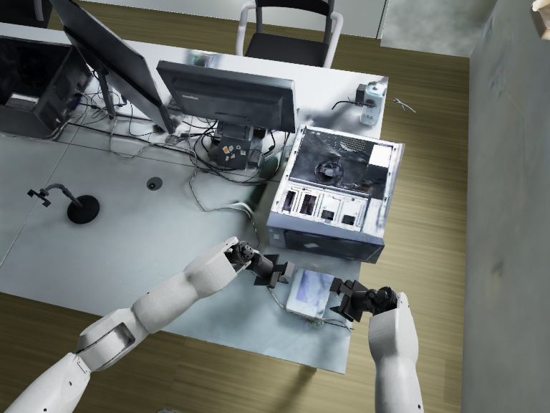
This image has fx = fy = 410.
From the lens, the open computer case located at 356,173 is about 1.50 meters away.
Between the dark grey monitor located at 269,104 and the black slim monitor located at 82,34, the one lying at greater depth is the black slim monitor.
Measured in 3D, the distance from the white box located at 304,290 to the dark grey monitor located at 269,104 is 0.59 meters.
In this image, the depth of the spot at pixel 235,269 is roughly 1.20 meters.
